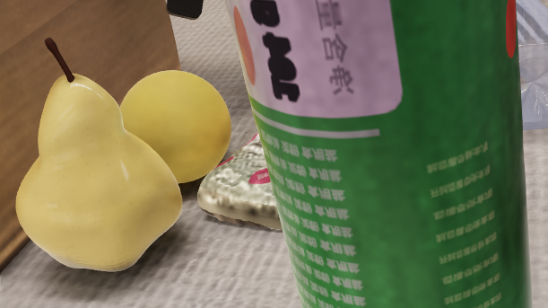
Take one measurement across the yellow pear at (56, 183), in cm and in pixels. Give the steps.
Actual size ≈ 6.9 cm
Edges: (19, 221), (121, 119)
Apparent size = sqrt((121 - 19)^2 + (221 - 119)^2) = 144 px
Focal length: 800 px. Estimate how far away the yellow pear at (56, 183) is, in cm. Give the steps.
Depth = focal length * actual size / apparent size = 800 * 6.9 / 144 = 38.3 cm
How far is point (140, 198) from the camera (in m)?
0.38
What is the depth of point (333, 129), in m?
0.17
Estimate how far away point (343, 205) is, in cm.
17.9
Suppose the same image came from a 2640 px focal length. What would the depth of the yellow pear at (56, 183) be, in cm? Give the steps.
Depth = focal length * actual size / apparent size = 2640 * 6.9 / 144 = 126.5 cm
